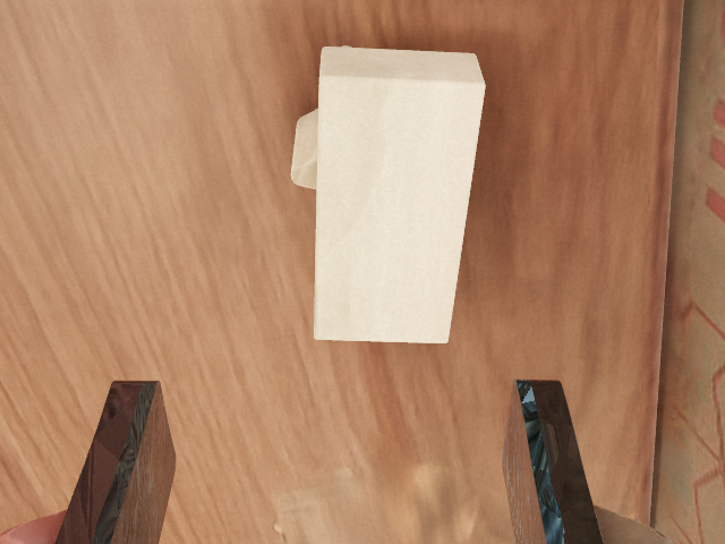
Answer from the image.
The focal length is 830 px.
Give the 3D distance separating the surface at (222,518) and the surface at (201,330).
1. 3.7cm
2. 8.1cm
3. 17.9cm
4. 39.4cm
2. 8.1cm
If I'm looking through this camera, how far away is the surface at (613,424)?
1. 25.3cm
2. 12.6cm
3. 17.8cm
1. 25.3cm
Depth to the surface at (270,321), please.
1. 22.7cm
2. 14.6cm
3. 35.5cm
4. 9.3cm
1. 22.7cm
Can you tell how far the surface at (201,330) is from the camera?
1. 22.9cm
2. 65.0cm
3. 38.6cm
4. 13.6cm
1. 22.9cm
The surface at (613,424) from the surface at (104,139), distance?
1. 10.0cm
2. 16.7cm
2. 16.7cm
What's the depth to the surface at (233,416)?
1. 24.9cm
2. 11.3cm
1. 24.9cm
Depth-wise, which is further back, the surface at (222,518) or the surface at (640,190)?
1. the surface at (640,190)
2. the surface at (222,518)
2. the surface at (222,518)
how far the surface at (233,416) from the surface at (640,190)
1. 13.2cm
2. 21.4cm
1. 13.2cm
